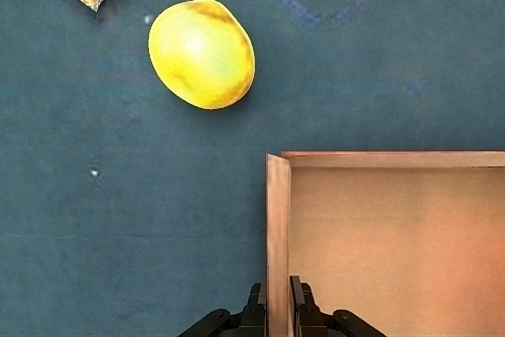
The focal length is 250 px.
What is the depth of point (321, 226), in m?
0.23
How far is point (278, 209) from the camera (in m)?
0.13
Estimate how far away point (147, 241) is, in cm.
24.7
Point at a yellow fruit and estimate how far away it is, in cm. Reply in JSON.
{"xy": [203, 43], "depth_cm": 15.8}
